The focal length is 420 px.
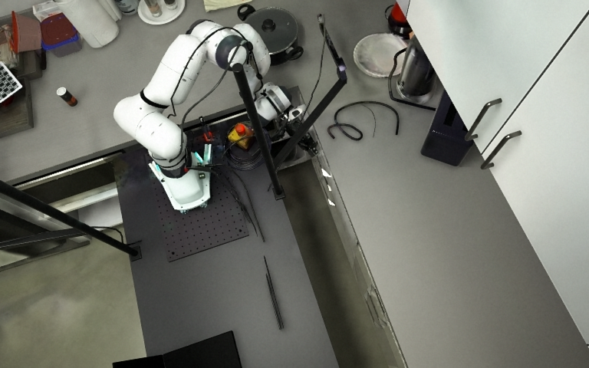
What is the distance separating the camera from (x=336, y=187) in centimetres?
166.7

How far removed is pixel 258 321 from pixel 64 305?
5.320ft

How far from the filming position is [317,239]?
2.482 meters

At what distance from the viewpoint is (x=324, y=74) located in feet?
5.937

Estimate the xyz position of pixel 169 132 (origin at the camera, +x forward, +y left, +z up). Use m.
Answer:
(1.220, 0.362, 0.149)

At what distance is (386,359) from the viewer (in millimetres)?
2064

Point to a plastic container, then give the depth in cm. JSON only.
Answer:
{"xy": [66, 49], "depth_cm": 193.3}

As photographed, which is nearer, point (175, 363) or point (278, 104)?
point (175, 363)

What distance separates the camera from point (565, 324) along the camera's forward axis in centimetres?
137.4

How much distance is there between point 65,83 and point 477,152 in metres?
1.789

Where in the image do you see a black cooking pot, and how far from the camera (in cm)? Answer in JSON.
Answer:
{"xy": [294, 50], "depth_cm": 173.8}

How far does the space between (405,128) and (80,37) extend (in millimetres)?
1560

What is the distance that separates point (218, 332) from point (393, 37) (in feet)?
4.543

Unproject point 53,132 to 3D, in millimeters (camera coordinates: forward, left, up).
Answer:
(1818, 1037, 223)

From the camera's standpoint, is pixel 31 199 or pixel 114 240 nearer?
pixel 31 199

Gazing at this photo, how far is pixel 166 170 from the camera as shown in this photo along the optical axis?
4.745ft

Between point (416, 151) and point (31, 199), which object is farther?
point (416, 151)

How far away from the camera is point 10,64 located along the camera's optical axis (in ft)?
6.156

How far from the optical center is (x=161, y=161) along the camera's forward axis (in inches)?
54.17
